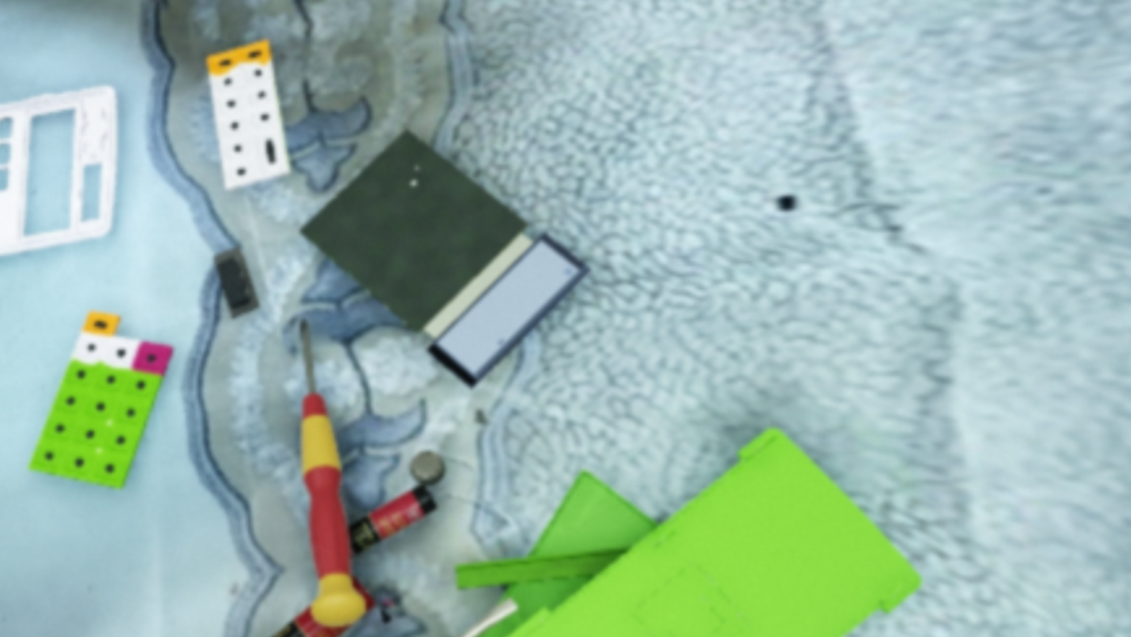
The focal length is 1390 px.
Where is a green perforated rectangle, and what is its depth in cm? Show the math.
Position in the image: (97, 387)
Opposite edges: (74, 480), (126, 339)
Apparent size = √((126 − 74)² + (480 − 339)²) = 150 px
Physical size ≈ 5.6 cm
Distance = focal length × physical size / apparent size = 1390 × 5.6 / 150 = 51.9 cm
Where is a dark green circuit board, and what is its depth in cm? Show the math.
Position in the image: (385, 231)
Opposite edges: (389, 310), (494, 198)
Apparent size = √((494 − 389)² + (310 − 198)²) = 154 px
Physical size ≈ 5.6 cm
Distance = focal length × physical size / apparent size = 1390 × 5.6 / 154 = 50.5 cm
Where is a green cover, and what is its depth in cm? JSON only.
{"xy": [774, 591], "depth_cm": 42.6}
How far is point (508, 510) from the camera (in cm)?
46.0
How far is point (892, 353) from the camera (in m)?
0.45
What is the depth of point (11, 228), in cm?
54.8
